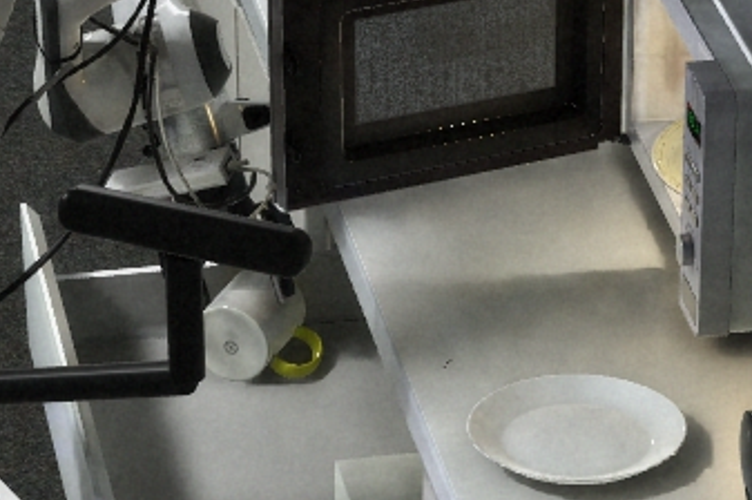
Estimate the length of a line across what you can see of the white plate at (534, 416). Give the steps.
Physical size ≈ 18.9 cm
Edge pixels: (466, 429), (687, 429)
Apparent size = 687 - 466 = 221 px
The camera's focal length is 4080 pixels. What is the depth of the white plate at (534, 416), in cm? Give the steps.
Distance = focal length * physical size / apparent size = 4080 * 18.9 / 221 = 348.9 cm
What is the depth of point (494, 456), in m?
3.445
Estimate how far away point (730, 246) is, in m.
3.596
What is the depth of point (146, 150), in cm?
395.4
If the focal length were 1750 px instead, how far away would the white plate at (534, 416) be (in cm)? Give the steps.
Distance = focal length * physical size / apparent size = 1750 * 18.9 / 221 = 149.7 cm
